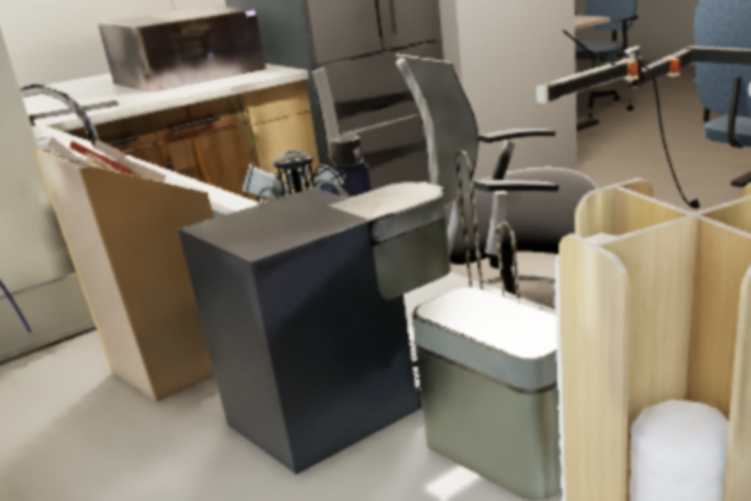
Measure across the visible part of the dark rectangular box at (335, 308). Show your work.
Actual size ~ 38.1 cm
Edge pixels: (306, 190), (368, 437)
Size in pixels = sqrt((368 - 306)**2 + (437 - 190)**2) = 255 px
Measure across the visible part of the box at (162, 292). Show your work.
Actual size ~ 40.8 cm
Edge pixels: (111, 146), (195, 384)
Size in pixels = sqrt((195 - 111)**2 + (384 - 146)**2) = 252 px
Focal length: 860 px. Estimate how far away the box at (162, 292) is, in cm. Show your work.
Distance = focal length * actual size / size in pixels = 860 * 40.8 / 252 = 139.2 cm
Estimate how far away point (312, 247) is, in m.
1.13
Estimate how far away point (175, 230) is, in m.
1.37
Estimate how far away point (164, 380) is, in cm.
143.5
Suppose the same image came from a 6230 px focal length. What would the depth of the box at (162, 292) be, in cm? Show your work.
Distance = focal length * actual size / size in pixels = 6230 * 40.8 / 252 = 1008.7 cm
